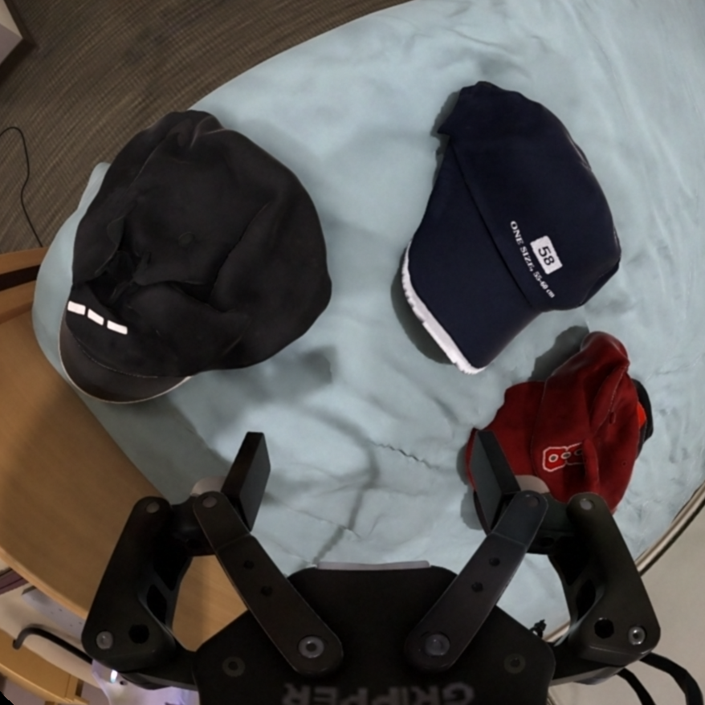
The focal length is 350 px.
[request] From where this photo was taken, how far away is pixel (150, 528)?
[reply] roughly 0.084 m
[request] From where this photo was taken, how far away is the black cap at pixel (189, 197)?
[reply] roughly 0.188 m
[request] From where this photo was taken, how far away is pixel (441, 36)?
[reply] roughly 0.196 m
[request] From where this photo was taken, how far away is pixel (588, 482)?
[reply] roughly 0.261 m
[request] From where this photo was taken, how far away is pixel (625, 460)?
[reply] roughly 0.253 m
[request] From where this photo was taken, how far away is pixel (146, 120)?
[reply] roughly 0.778 m
